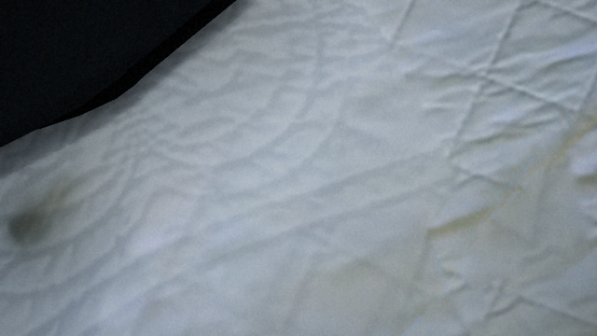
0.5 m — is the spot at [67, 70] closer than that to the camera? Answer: Yes
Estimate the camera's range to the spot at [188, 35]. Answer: Approx. 0.210 m
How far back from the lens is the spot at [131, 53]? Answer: Approx. 0.198 m
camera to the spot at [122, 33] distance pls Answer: Approx. 0.197 m
